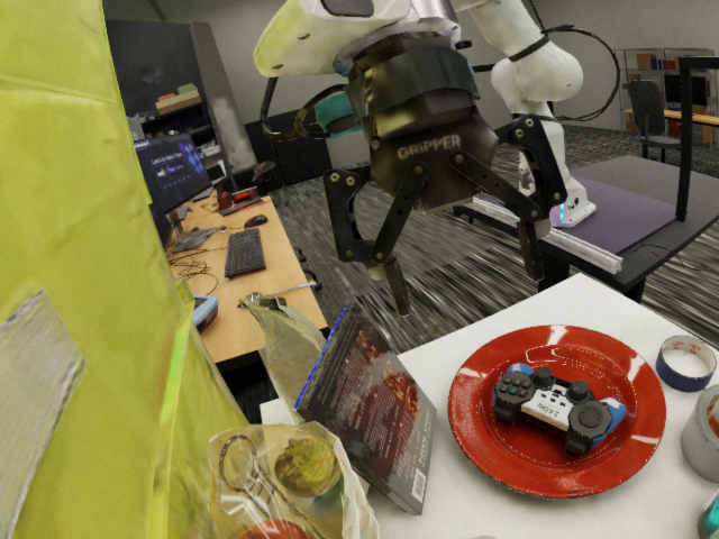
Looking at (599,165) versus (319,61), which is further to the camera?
(599,165)

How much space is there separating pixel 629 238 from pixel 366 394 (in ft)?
2.220

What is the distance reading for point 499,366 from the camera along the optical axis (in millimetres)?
418

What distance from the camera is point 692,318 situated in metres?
1.215

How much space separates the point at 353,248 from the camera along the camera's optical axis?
0.222 m

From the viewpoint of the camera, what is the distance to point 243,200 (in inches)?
75.88

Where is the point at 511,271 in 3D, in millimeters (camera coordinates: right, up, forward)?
(922, -10, 2048)

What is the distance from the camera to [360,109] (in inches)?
7.88

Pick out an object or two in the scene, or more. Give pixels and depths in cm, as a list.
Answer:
- dark box (382, 402): 31.0 cm
- black keyboard (249, 256): 108.0 cm
- blue tape roll (681, 343): 34.1 cm

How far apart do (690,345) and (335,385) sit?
46.9 centimetres

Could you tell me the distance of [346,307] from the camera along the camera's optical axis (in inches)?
13.78

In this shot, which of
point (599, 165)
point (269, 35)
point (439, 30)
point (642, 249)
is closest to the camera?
point (269, 35)

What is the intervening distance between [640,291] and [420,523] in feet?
4.478

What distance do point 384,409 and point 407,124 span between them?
0.788 feet

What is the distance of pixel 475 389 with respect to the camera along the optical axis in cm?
39.2

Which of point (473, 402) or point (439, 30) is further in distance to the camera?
point (473, 402)

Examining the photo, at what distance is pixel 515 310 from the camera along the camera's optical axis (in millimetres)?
534

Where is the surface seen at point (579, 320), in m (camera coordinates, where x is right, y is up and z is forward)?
(0.331, -0.077, 0.469)
